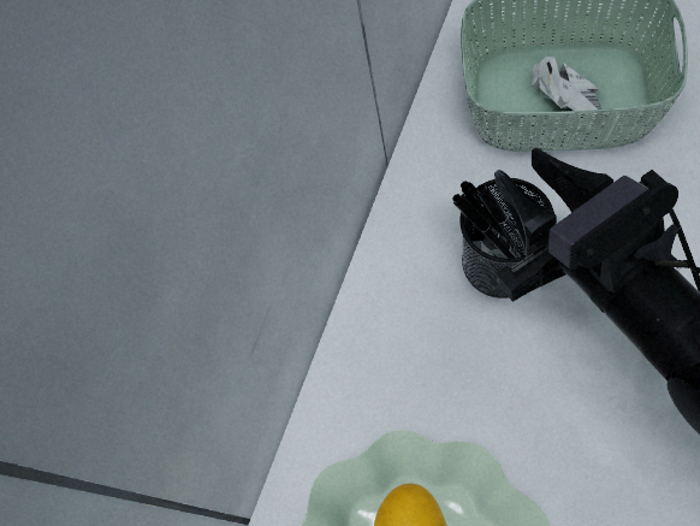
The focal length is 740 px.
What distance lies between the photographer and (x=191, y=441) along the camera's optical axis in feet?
1.69

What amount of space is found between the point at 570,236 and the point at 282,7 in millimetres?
231

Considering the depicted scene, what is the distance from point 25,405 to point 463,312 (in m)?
0.49

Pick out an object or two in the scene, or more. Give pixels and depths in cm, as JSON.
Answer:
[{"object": "black pen", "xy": [492, 236], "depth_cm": 68.4}, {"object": "crumpled waste paper", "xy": [546, 71], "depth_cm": 79.5}, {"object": "green basket", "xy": [499, 107], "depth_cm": 82.0}]

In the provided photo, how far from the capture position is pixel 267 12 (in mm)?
445

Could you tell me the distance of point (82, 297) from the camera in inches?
13.53

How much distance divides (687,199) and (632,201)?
0.33 meters

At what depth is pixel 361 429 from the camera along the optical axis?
2.343 feet

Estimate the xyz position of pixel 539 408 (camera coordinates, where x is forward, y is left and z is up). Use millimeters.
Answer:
(698, -177, -136)

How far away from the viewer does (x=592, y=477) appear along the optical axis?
2.196ft

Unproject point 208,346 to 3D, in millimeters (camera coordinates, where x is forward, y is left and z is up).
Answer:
(497, 95, -56)

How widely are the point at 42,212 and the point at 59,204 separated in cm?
1.0

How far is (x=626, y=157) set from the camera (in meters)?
0.78

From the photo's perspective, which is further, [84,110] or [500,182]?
[500,182]

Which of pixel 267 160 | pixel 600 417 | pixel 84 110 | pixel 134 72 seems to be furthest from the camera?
pixel 600 417

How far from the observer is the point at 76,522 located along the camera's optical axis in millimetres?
395

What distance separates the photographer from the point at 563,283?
74.0 centimetres

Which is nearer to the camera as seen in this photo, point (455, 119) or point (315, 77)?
point (315, 77)
